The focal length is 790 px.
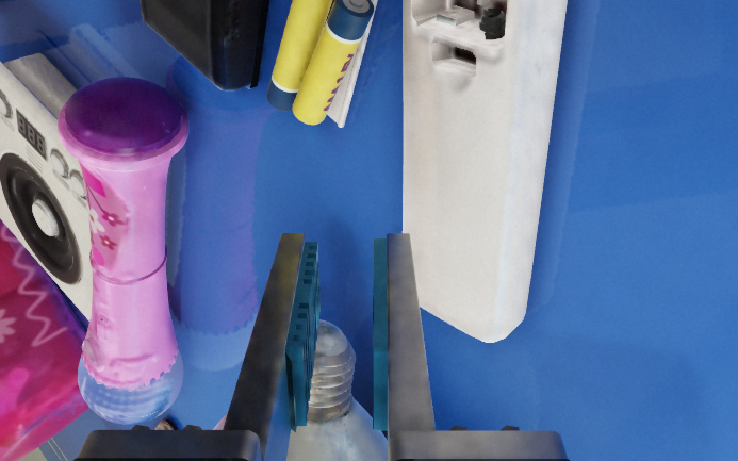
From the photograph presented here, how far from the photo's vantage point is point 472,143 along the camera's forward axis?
183mm

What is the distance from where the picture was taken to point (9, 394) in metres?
0.478

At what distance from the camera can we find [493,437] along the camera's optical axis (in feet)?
0.390

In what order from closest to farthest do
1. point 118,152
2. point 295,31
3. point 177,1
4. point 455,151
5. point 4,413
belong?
point 455,151 < point 295,31 < point 177,1 < point 118,152 < point 4,413

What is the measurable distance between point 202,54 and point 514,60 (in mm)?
116

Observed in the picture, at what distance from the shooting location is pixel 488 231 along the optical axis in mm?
193

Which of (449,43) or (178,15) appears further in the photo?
(178,15)

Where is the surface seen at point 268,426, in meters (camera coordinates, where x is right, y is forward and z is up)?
(-0.017, 0.133, -0.033)

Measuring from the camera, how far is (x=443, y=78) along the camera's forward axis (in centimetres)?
18.1

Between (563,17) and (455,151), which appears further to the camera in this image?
(455,151)

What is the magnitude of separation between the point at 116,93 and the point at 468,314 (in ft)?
0.510

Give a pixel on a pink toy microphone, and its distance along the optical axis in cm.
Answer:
(130,267), 32.3 cm

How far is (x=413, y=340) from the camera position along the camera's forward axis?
0.506ft

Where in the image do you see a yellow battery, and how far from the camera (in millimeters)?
(314,88), 222 millimeters

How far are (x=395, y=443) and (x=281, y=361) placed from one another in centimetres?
3.8

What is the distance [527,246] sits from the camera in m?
0.199

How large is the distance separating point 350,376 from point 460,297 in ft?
0.201

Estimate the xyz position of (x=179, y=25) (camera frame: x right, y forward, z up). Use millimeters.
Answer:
(-59, 246, 64)

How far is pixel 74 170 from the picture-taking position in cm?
33.3
